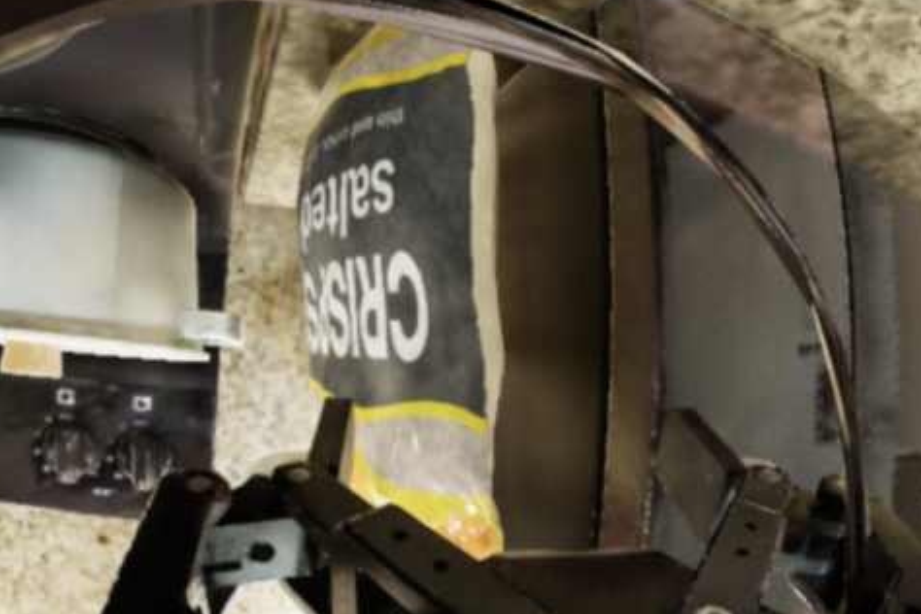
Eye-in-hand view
[request] my fingertips and the white pot at column 63, row 201, less than 20 in apart?
[reply] yes
[request] At what distance from the camera does the cookware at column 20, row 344 appear? Give it in inches. Round it. Use a full sentence.
[reply] Relative to the camera, the cookware sits at a depth of 13 in.
[request] Quick one: lateral offset from the jaws to the range knob at column 68, row 463? Give it in inches. Round it. Use a full sentence.
[reply] Compared with the fingertips, the range knob at column 68, row 463 sits off to the side by 13 in left.
[request] Up or down in my own frame, to aim at the range knob at column 68, row 463? Use a full sentence.
[reply] In the camera picture, the jaws need to travel toward the range knob at column 68, row 463 by going down.
[request] Distance from the jaw tips to the range knob at column 68, row 463 along the approach axis? Give it in inches. Round it. Use a full sentence.
[reply] To be level with the range knob at column 68, row 463, the gripper must still advance 10 in.
[request] Which way must you shift to be aligned with the cookware: left or right? Use a full sentence.
[reply] The cookware lies to the gripper's left.
[request] Horizontal and vertical move so the jaws point at pixel column 564, row 20? Give it in inches. Round it. Use a full sentence.
[reply] To face pixel column 564, row 20 head-on, the hand should translate 2 in right and 6 in up.
[request] what's the forward distance to pixel column 564, row 20 from the fingertips along the gripper's axis
Give it in inches. Round it. Use a full sentence.
[reply] Depth-wise, along the approach, pixel column 564, row 20 lies in front of the fingers by 7 in.
